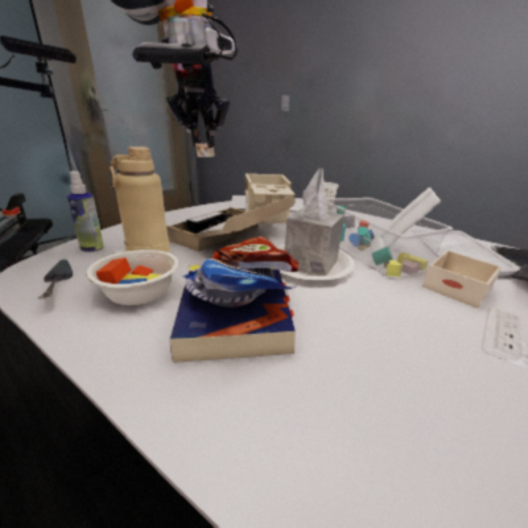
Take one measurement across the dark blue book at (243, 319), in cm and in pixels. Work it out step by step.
True size ≈ 18.6 cm
Endpoints: (174, 324), (293, 316)
Size in the image = sqrt((293 - 174)^2 + (324 - 316)^2) = 119 px
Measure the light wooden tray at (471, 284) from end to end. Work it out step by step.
True size ≈ 16.4 cm
Endpoints: (430, 264), (492, 288)
Size in the image = sqrt((492 - 430)^2 + (288 - 264)^2) = 66 px
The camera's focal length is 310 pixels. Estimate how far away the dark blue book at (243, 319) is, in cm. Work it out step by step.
Depth = focal length * true size / size in the image = 310 * 18.6 / 119 = 48.5 cm
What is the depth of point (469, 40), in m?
1.811
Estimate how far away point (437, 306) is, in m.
0.681
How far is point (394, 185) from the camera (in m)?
2.312
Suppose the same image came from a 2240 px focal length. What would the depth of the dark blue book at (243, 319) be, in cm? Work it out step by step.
Depth = focal length * true size / size in the image = 2240 * 18.6 / 119 = 350.1 cm
